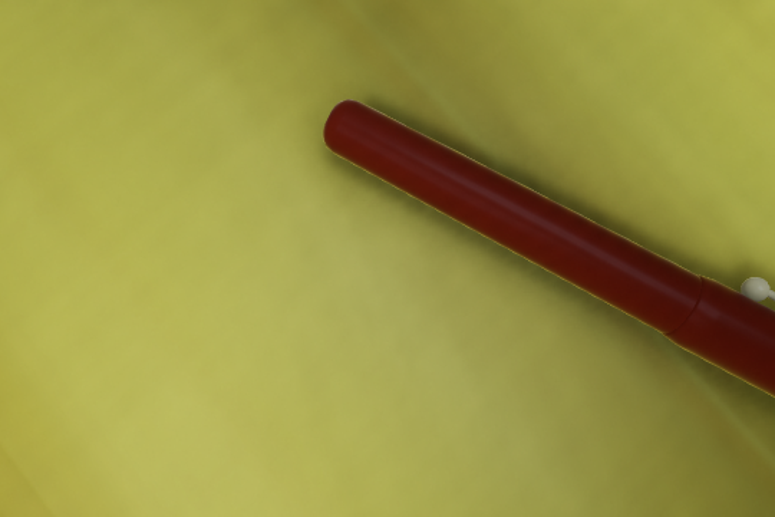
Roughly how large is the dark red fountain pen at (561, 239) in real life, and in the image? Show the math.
Actual size ≈ 7.7 cm
Edges: (330, 114), (691, 310)
Size in pixels = √((691 - 330)² + (310 - 114)²) = 411 px
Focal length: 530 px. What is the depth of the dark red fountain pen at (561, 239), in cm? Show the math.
Depth = focal length × actual size / size in pixels = 530 × 7.7 / 411 = 9.9 cm
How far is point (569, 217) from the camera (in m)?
0.101
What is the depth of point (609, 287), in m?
0.100
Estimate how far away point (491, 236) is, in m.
0.104
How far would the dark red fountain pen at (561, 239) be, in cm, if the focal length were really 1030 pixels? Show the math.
Depth = focal length × actual size / size in pixels = 1030 × 7.7 / 411 = 19.3 cm
